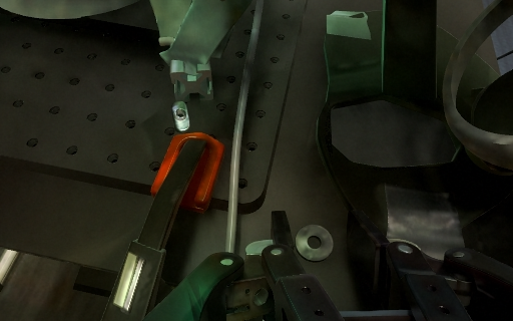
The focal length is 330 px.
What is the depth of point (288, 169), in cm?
20.4
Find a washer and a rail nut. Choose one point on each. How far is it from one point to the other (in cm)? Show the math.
Washer: pixel (309, 251), depth ≈ 17.4 cm
Rail nut: pixel (181, 124), depth ≈ 20.2 cm
Gap across the image ≈ 10.0 cm
Depth gap = 20.2 − 17.4 = 2.8 cm
Straight-line distance = √(gap across the image² + depth gap²) = √(10.0² + 2.8²) = 10.4 cm
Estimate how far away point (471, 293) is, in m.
0.11
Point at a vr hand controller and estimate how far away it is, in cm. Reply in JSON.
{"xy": [487, 139], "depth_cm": 12.2}
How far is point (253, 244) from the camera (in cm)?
13.8
